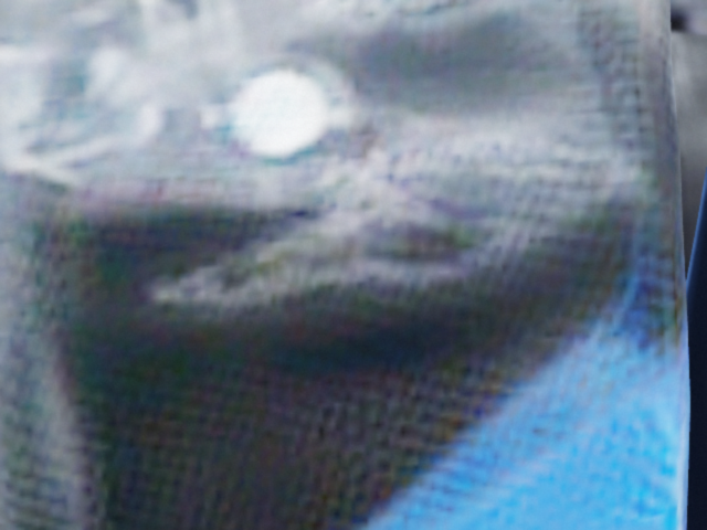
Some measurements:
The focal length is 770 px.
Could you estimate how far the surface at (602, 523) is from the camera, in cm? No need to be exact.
9 centimetres

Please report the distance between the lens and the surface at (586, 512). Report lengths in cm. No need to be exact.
9 centimetres

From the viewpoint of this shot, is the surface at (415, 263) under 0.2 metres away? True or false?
true

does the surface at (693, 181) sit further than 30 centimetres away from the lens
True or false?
false

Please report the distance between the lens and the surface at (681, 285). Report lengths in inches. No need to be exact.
4 inches

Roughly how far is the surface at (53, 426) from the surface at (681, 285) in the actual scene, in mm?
77 millimetres

